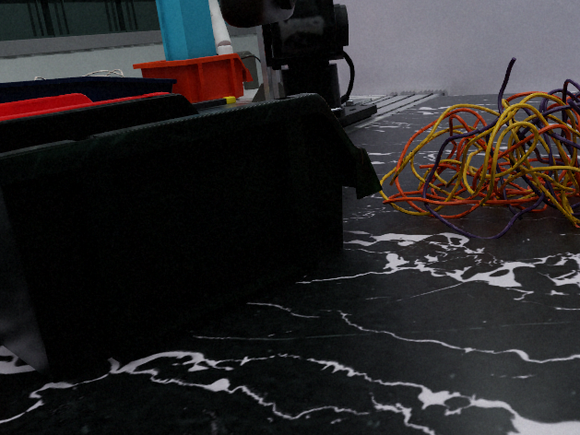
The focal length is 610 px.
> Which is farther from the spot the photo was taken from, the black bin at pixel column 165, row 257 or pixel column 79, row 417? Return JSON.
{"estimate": "black bin at pixel column 165, row 257"}
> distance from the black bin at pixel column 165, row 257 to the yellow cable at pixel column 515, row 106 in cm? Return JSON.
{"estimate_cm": 16.7}
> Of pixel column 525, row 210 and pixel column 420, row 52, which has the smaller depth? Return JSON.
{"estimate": "pixel column 525, row 210"}
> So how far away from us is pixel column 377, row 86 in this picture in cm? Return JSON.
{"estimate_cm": 97.0}
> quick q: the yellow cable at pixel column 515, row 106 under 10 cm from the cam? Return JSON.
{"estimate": false}
